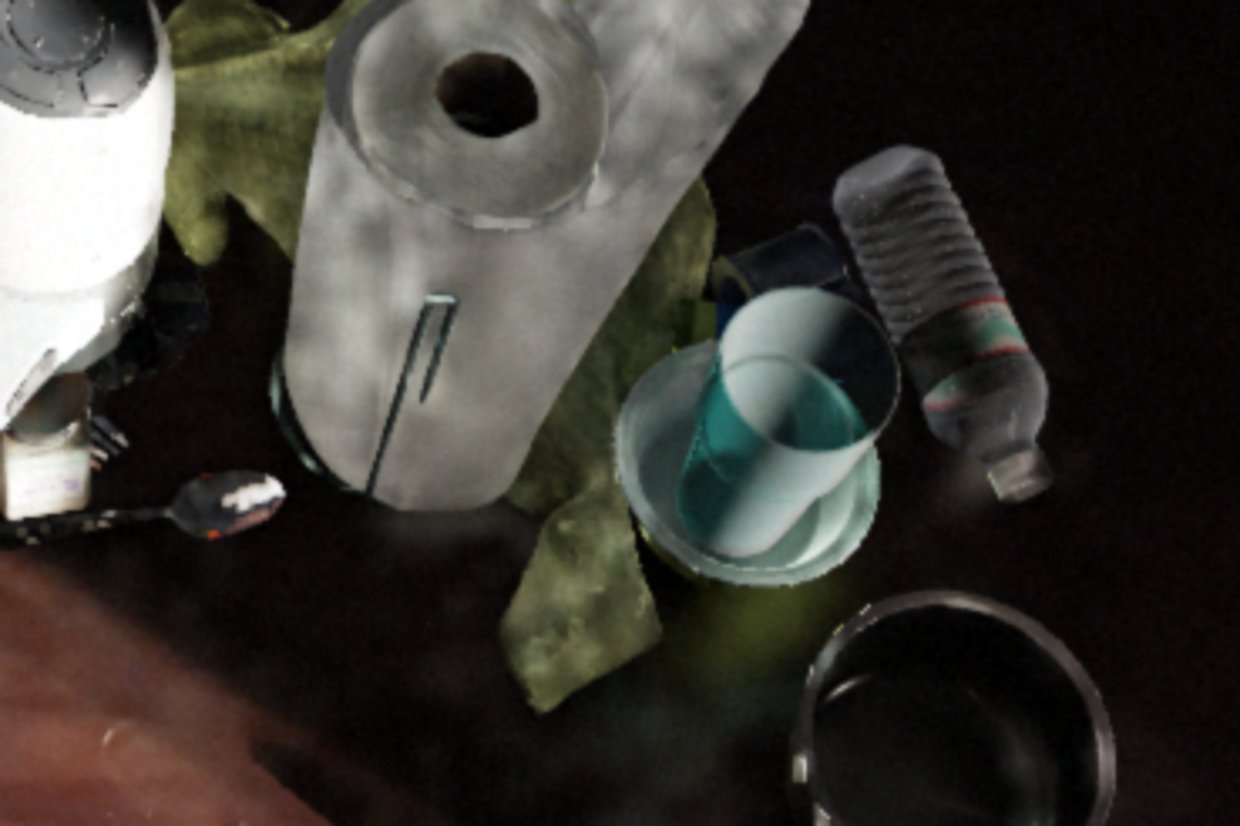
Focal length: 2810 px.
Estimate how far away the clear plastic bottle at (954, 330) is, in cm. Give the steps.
Physical size ≈ 17.5 cm
Opposite edges: (876, 154), (1011, 455)
Size in the image = √((1011 - 876)² + (455 - 154)²) = 330 px
Depth = focal length · physical size / size in the image = 2810 · 17.5 / 330 = 149.0 cm
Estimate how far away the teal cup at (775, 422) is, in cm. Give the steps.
Physical size ≈ 8.0 cm
Opposite edges: (702, 386), (856, 463)
Size in the image = √((856 - 702)² + (463 - 386)²) = 172 px
Depth = focal length · physical size / size in the image = 2810 · 8.0 / 172 = 130.7 cm
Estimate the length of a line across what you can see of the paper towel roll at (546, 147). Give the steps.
Physical size ≈ 16.3 cm
Opposite edges: (348, 23), (665, 222)
Size in the image = √((665 - 348)² + (222 - 23)²) = 374 px
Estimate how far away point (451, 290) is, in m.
1.217
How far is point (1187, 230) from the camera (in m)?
1.569
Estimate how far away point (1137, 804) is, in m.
1.410
